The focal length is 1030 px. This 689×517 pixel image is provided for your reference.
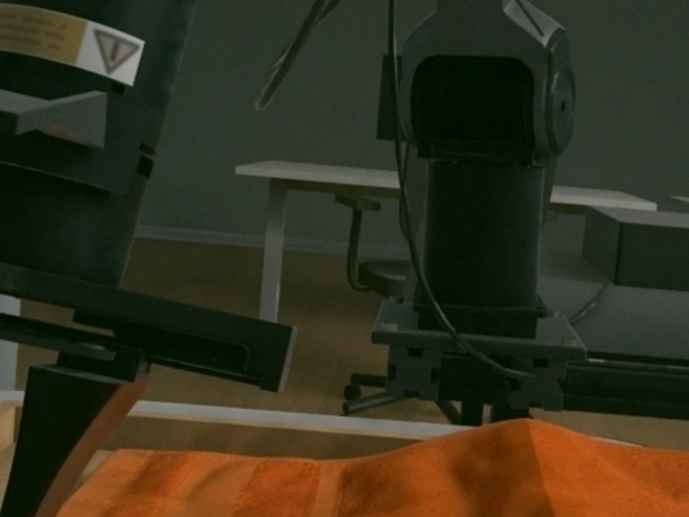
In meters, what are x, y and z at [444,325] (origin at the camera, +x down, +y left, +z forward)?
(0.036, -0.055, 0.558)

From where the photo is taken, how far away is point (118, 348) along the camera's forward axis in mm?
300

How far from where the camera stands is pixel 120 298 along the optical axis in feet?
0.94

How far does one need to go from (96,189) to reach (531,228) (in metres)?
0.35

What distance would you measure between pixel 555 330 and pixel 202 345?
1.199 feet

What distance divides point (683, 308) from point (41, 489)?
0.79 metres

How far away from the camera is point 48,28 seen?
0.29 metres

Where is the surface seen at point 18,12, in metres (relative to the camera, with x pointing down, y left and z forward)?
(-0.068, 0.089, 0.291)

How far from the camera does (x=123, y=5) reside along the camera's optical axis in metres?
0.29

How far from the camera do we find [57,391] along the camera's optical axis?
0.929 feet

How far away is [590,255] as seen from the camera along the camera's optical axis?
1.26 metres

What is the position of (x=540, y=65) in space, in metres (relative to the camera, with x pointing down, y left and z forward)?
(-0.109, -0.110, 0.566)

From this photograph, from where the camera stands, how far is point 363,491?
0.41 metres

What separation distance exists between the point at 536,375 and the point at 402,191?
5.30 inches

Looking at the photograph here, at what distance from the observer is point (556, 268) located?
1.19m

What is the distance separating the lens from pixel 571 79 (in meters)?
0.60

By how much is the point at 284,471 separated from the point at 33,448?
0.528 ft

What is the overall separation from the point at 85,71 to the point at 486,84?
33.6 centimetres
